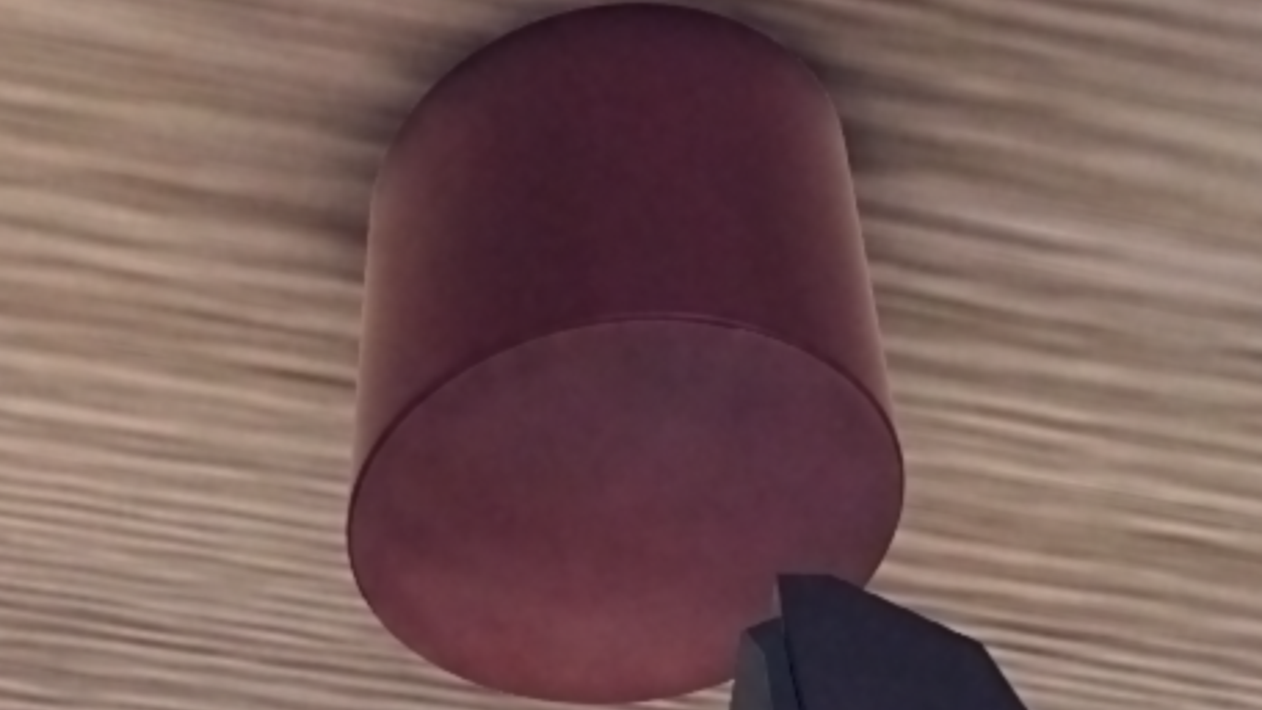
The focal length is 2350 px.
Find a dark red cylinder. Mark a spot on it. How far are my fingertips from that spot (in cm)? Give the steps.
Where the fingertips would meet: pixel (261, 699), depth: about 12.9 cm
Dark red cylinder: pixel (578, 233), depth: about 16.3 cm
Ahead = object depth - fingertip depth = 16.3 - 12.9 = 3.4 cm
Right of the fingertips: about 2.0 cm
Down from the fingertips: about -2.9 cm
Total distance = sqrt(ahead^2 + right^2 + down^2) = sqrt(3.4^2 + 2.0^2 + (-2.9)^2) = 4.9 cm
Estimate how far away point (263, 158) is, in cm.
19.6
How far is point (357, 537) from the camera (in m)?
0.170
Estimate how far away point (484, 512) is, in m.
0.167
